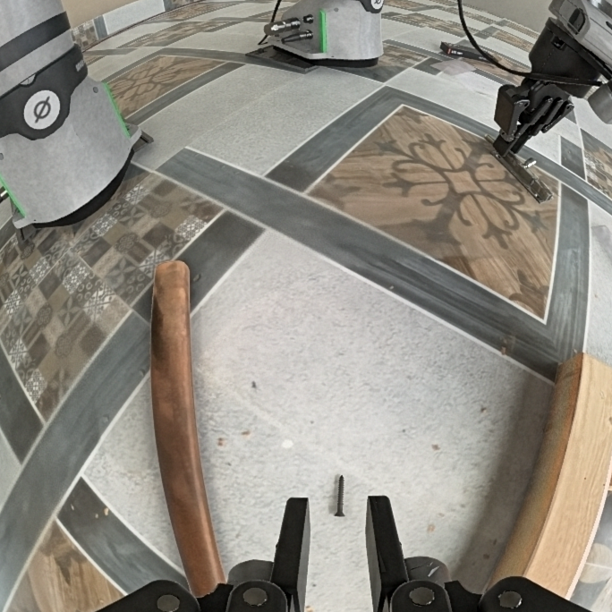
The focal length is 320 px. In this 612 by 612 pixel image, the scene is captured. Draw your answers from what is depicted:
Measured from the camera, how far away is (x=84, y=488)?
171mm

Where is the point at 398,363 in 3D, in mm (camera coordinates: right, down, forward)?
(63, 40, 214)

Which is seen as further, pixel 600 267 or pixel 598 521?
pixel 600 267

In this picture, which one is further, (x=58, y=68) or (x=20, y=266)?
(x=20, y=266)

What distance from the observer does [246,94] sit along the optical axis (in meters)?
0.398

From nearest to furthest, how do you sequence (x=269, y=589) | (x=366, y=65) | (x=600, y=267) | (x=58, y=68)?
(x=269, y=589), (x=58, y=68), (x=600, y=267), (x=366, y=65)

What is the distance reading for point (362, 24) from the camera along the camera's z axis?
36.2 cm

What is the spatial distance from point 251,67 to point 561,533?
2.309 feet

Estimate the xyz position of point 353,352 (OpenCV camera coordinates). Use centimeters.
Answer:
(3.3, 3.2, 21.9)

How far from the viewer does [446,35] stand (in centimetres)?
63.6

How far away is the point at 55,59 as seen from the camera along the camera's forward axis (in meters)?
0.158

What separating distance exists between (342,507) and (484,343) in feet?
0.511

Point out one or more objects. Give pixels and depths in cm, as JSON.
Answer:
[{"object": "curved brown rod", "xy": [203, 558], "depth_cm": 14.1}, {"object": "metal tower bolt", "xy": [518, 172], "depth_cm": 31.2}]

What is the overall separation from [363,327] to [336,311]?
2.3cm

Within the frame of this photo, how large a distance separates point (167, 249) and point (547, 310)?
33.9 centimetres

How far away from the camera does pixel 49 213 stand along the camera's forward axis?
0.247 metres

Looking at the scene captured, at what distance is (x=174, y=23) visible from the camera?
28.91 inches

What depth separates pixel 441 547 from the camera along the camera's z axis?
15.3 centimetres
